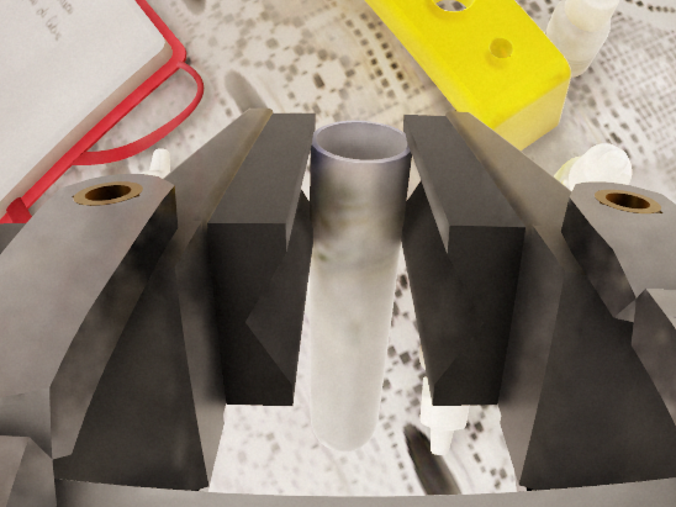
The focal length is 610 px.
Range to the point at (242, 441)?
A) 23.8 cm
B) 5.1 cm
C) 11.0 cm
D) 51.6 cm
A

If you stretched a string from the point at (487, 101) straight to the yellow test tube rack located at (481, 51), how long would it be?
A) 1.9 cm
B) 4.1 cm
A

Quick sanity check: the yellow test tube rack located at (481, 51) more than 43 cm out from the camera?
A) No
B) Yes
A

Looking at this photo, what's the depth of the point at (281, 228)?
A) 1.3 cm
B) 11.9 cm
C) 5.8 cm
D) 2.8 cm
C

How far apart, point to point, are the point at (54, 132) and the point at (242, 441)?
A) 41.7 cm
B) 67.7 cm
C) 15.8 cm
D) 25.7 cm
C

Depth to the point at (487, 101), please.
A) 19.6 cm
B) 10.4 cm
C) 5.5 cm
A

